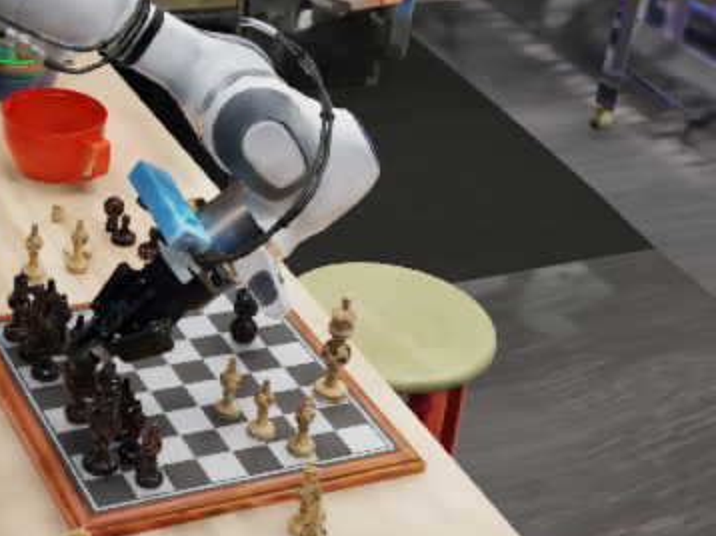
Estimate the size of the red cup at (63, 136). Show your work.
True size ≈ 12.8 cm
Endpoints: (4, 136), (103, 136)
Apparent size = 103 - 4 = 99 px
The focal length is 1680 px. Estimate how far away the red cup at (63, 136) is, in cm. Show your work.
Depth = focal length · true size / apparent size = 1680 · 12.8 / 99 = 217.2 cm
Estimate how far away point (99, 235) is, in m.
2.062
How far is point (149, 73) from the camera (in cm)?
159.6
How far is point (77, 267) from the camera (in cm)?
197.4
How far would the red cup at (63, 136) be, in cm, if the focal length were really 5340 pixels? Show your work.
Depth = focal length · true size / apparent size = 5340 · 12.8 / 99 = 690.4 cm
